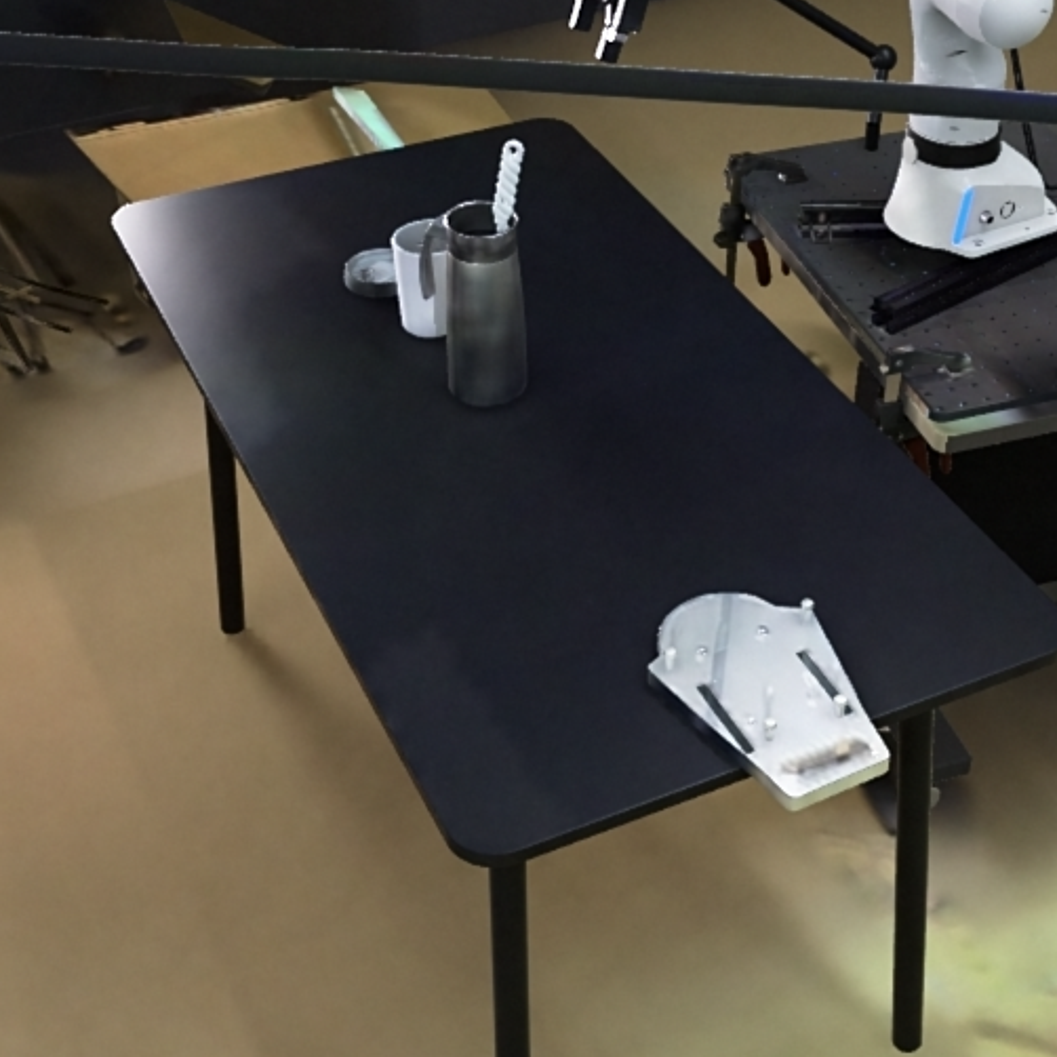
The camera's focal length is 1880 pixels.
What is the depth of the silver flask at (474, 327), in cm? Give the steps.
Actual span ≈ 23.9 cm
Opposite edges: (465, 204), (480, 406)
Span in pixels = √((480 - 465)² + (406 - 204)²) = 203 px
Depth = focal length · actual span / span in pixels = 1880 · 23.9 / 203 = 221.3 cm
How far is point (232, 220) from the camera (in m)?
2.573
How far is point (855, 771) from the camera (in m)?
1.751
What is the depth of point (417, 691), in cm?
185.2
